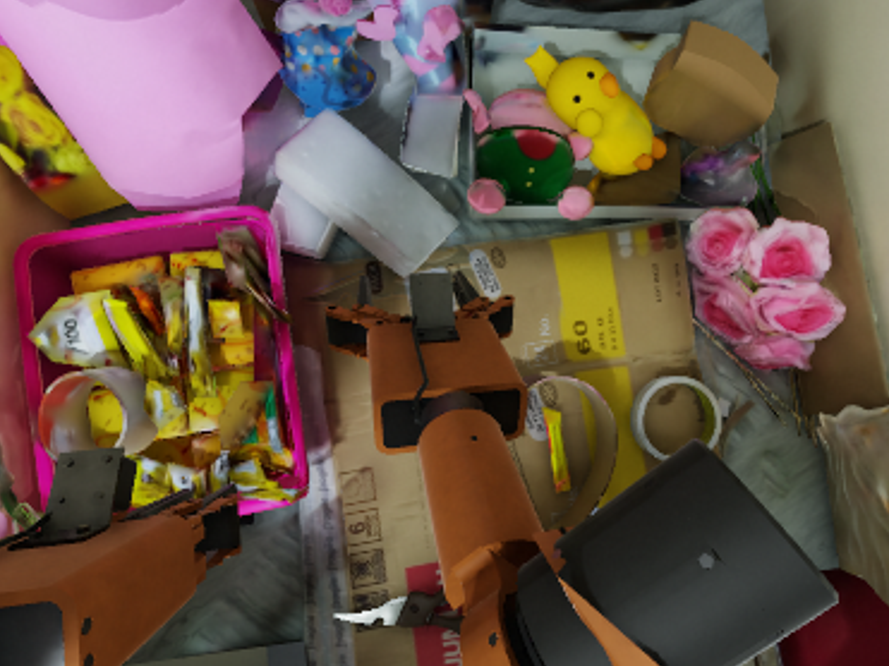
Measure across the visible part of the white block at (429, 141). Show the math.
Real size ≈ 7.9 cm
Endpoints: (427, 172), (433, 96)
Size in pixels = √((433 − 427)² + (172 − 96)²) = 76 px
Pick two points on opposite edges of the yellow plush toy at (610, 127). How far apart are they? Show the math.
Real size ≈ 13.7 cm
Endpoints: (561, 62), (642, 170)
Size in pixels = √((642 − 561)² + (170 − 62)²) = 135 px
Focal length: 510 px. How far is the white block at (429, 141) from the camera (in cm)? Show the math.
Distance from the camera = focal length × real size ÷ size in pixels = 510 × 7.9 ÷ 76 = 53.0 cm
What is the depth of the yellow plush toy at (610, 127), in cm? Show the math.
Distance from the camera = focal length × real size ÷ size in pixels = 510 × 13.7 ÷ 135 = 51.8 cm
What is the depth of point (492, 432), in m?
0.241
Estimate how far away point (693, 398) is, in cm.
58.1
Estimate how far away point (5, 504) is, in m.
0.423
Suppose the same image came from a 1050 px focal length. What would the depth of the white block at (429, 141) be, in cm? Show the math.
Distance from the camera = focal length × real size ÷ size in pixels = 1050 × 7.9 ÷ 76 = 109.1 cm
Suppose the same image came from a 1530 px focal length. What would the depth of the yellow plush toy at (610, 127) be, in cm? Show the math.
Distance from the camera = focal length × real size ÷ size in pixels = 1530 × 13.7 ÷ 135 = 155.3 cm
